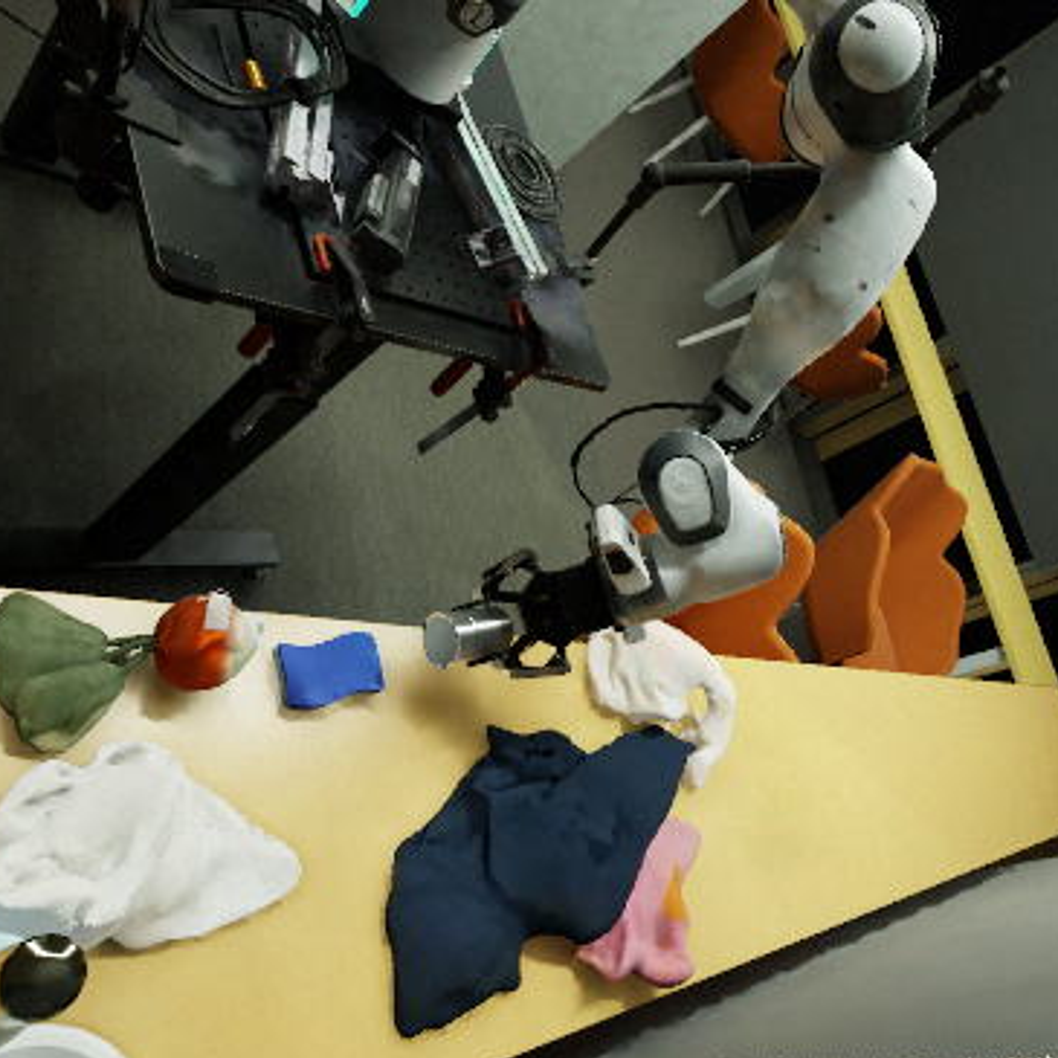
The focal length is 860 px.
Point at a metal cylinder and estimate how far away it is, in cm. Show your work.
Position in the image: (442, 636)
Edge pixels: (423, 642), (512, 632)
Size in pixels = √((512 - 423)² + (642 - 632)²) = 90 px
True size ≈ 9.4 cm
Distance from the camera = focal length · true size / size in pixels = 860 · 9.4 / 90 = 89.8 cm
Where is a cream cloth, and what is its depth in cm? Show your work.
Position in the image: (618, 673)
Edge pixels: (635, 724), (704, 648)
Size in pixels = √((704 - 635)² + (724 - 648)²) = 103 px
True size ≈ 14.7 cm
Distance from the camera = focal length · true size / size in pixels = 860 · 14.7 / 103 = 122.7 cm
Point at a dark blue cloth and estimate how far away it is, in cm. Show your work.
Position in the image: (549, 842)
Edge pixels: (438, 808), (605, 934)
Size in pixels = √((605 - 438)² + (934 - 808)²) = 209 px
True size ≈ 23.7 cm
Distance from the camera = focal length · true size / size in pixels = 860 · 23.7 / 209 = 97.5 cm
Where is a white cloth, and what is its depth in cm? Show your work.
Position in the image: (143, 853)
Edge pixels: (110, 742), (120, 944)
Size in pixels = √((120 - 110)² + (944 - 742)²) = 202 px
True size ≈ 14.9 cm
Distance from the camera = focal length · true size / size in pixels = 860 · 14.9 / 202 = 63.4 cm
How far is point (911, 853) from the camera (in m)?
1.734
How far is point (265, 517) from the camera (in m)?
1.764
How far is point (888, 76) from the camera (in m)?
0.712
